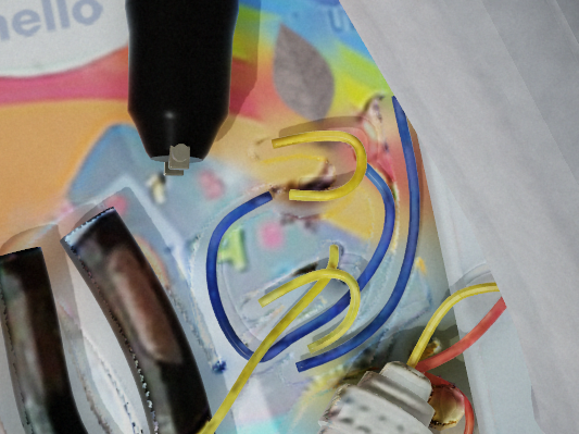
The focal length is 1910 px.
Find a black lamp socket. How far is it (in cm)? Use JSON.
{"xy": [188, 119], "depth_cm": 56.7}
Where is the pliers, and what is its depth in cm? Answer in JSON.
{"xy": [163, 334], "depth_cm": 57.4}
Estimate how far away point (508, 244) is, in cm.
30.5
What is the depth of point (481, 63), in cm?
26.1
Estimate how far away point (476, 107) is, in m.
0.271
